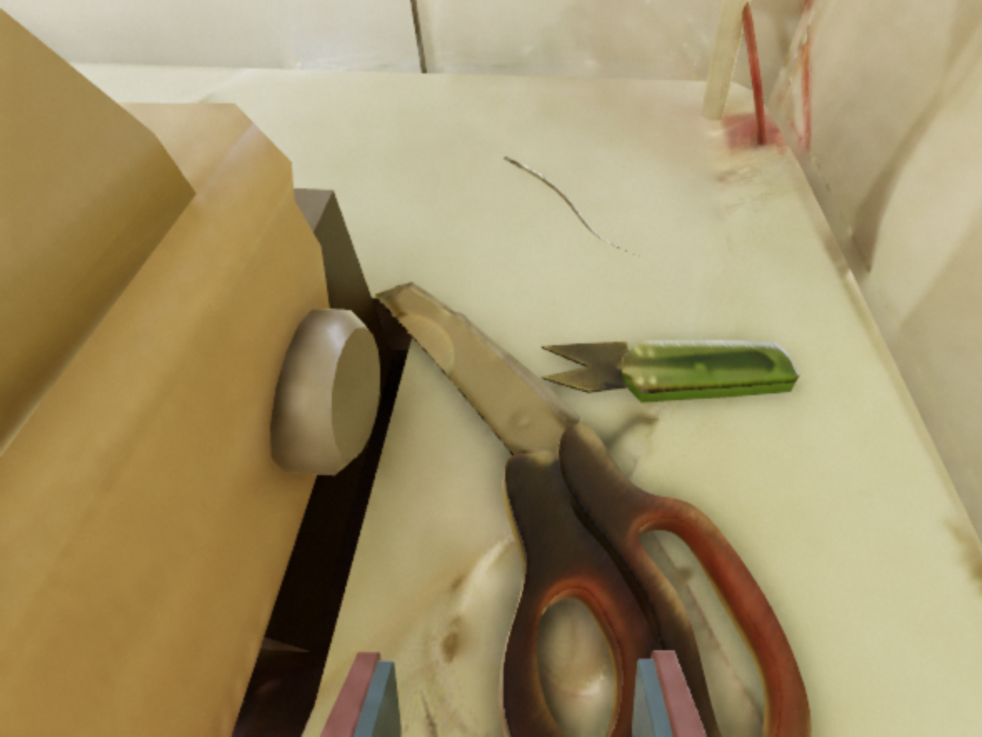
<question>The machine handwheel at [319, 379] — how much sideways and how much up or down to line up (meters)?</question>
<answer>0.061 left / 0.039 up</answer>
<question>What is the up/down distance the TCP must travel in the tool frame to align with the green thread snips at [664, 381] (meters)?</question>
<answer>0.016 up</answer>
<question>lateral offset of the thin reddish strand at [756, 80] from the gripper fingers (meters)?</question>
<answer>0.139 right</answer>
